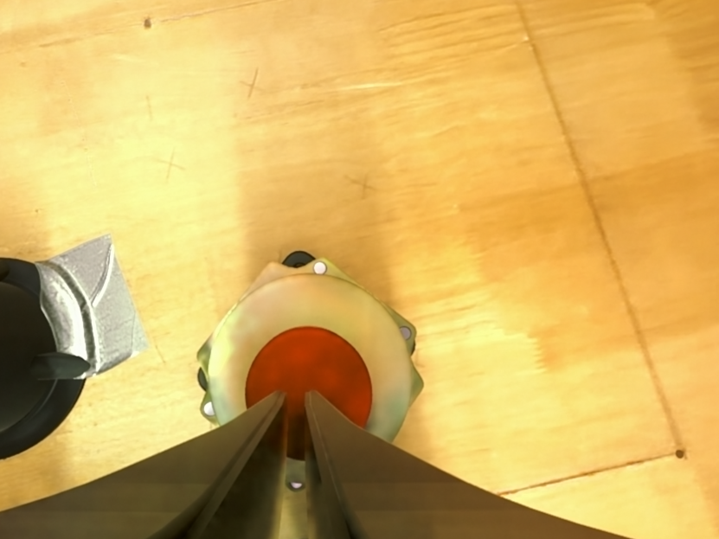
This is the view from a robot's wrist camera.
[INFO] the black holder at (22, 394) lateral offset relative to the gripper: 5 in left
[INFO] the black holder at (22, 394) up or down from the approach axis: down
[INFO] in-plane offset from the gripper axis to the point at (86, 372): 4 in left, 3 in down
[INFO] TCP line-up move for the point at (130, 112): 4 in left, 1 in up
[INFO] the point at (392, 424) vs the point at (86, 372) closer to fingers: the point at (392, 424)
